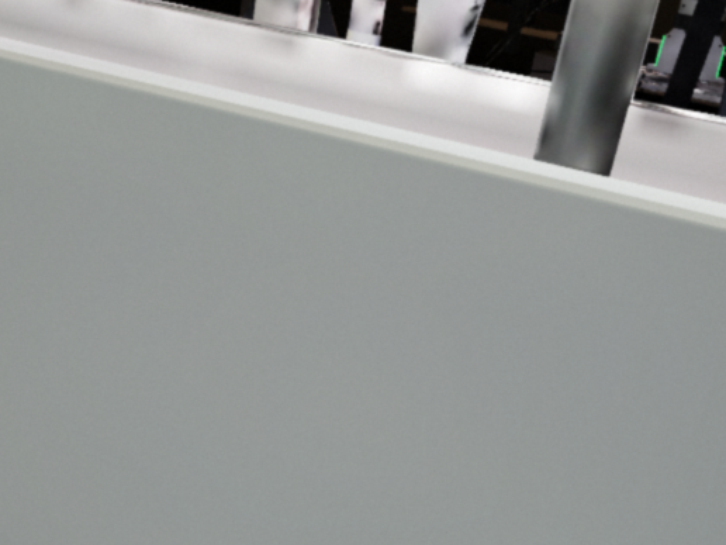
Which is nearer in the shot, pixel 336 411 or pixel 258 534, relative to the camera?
pixel 336 411

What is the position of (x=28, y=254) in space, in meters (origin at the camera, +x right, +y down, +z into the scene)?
(-0.289, -0.016, 0.757)

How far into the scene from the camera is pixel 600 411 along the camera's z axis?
63.1 centimetres

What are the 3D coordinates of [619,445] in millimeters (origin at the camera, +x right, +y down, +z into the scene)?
(185, 125, 633)

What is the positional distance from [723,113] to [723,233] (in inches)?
31.69

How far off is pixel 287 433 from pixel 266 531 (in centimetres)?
9.9

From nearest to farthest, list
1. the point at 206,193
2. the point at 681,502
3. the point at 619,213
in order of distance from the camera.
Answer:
the point at 619,213, the point at 681,502, the point at 206,193

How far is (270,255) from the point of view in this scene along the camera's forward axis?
26.88 inches

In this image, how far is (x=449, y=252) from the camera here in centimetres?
63.6

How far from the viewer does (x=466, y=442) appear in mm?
671

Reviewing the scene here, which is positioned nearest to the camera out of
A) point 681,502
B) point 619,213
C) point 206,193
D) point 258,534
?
point 619,213

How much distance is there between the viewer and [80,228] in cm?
73.3

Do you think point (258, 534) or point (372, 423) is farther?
point (258, 534)

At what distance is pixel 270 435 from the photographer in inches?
28.61

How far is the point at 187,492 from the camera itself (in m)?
0.770

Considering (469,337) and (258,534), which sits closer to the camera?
(469,337)

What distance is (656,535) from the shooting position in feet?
2.107

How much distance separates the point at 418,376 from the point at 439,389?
1.9 centimetres

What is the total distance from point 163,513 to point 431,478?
0.842ft

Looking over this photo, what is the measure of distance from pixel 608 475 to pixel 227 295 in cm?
32.2

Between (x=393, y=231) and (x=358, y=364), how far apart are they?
11.1 centimetres

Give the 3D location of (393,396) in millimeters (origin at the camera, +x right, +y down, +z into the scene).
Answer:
(23, 96, 681)

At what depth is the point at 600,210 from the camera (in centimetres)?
59.4
